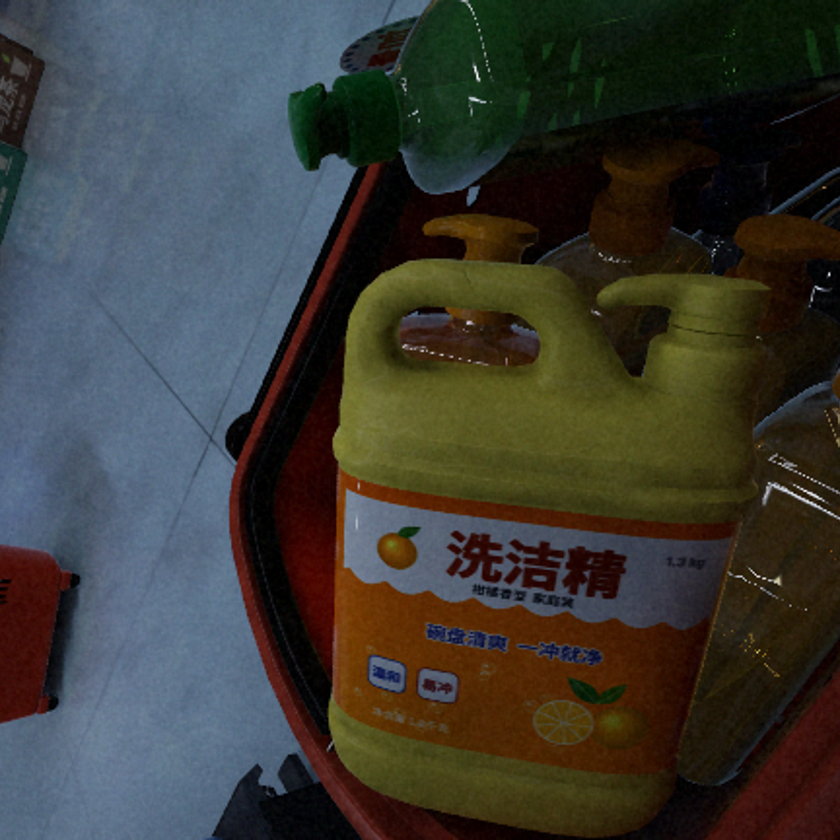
Q1. What is the length of the yellow dish soap jug at (522, 535) at its widest or tallest, whichever is longer?
[A] 14.4 inches
[B] 8.3 inches
A1. [B] 8.3 inches

Q2. Is the yellow dish soap jug at (522, 535)'s width bigger than 4 inches?
[A] Yes
[B] No
A2. [A] Yes

Q3. So how far away from us is the yellow dish soap jug at (522, 535) in this picture?
[A] 29.7 inches
[B] 15.5 inches
[C] 8.1 inches
[D] 4.2 inches
A3. [C] 8.1 inches

